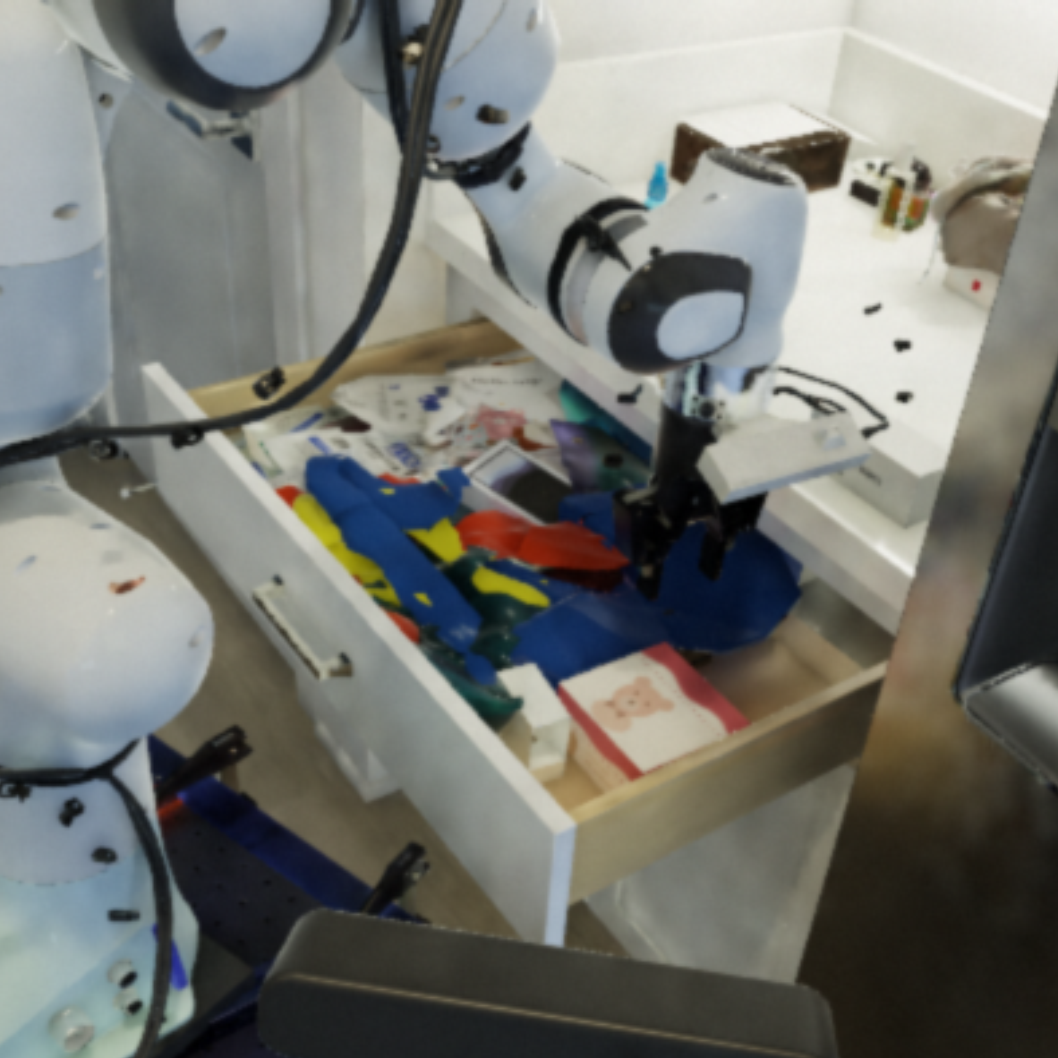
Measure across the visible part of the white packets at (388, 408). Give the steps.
True size ~ 13.5 cm
Edges: (347, 408), (466, 408)
Size in pixels = 466 - 347 = 119 px
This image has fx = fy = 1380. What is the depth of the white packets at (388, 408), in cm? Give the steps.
Distance from the camera = focal length * true size / size in pixels = 1380 * 13.5 / 119 = 156.6 cm
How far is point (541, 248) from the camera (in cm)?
91.8
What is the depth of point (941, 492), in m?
0.980
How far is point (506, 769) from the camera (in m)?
1.059
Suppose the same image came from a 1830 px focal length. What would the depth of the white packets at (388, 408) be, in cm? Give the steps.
Distance from the camera = focal length * true size / size in pixels = 1830 * 13.5 / 119 = 207.6 cm
